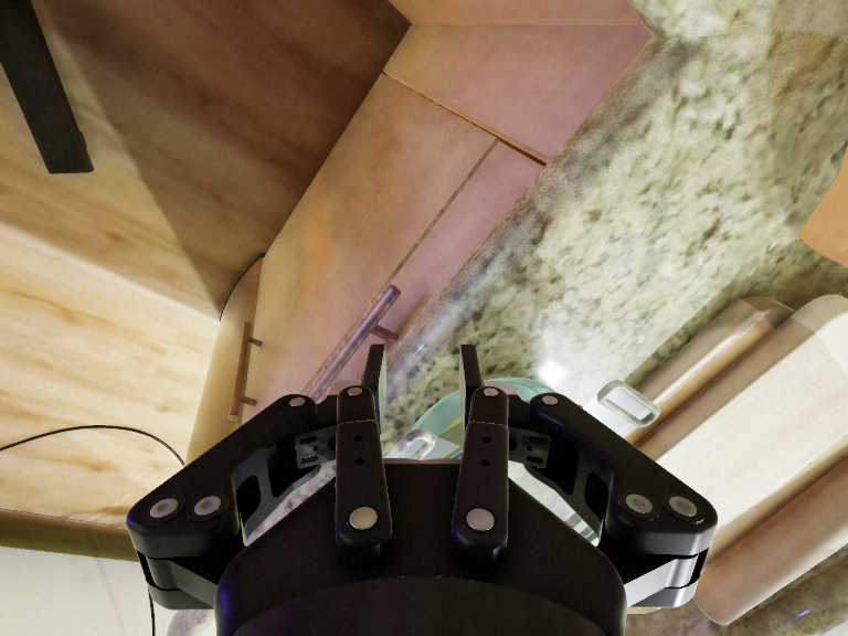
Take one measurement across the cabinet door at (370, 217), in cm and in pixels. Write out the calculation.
True span ≈ 46.2 cm
Edge pixels: (241, 420), (441, 106)
Span in pixels = sqrt((441 - 241)^2 + (420 - 106)^2) = 372 px
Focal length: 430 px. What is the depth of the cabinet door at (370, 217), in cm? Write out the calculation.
Depth = focal length * true span / span in pixels = 430 * 46.2 / 372 = 53.4 cm
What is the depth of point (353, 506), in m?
0.10
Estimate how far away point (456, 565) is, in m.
0.09
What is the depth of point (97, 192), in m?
0.91
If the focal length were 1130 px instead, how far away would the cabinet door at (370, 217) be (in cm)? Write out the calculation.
Depth = focal length * true span / span in pixels = 1130 * 46.2 / 372 = 140.3 cm
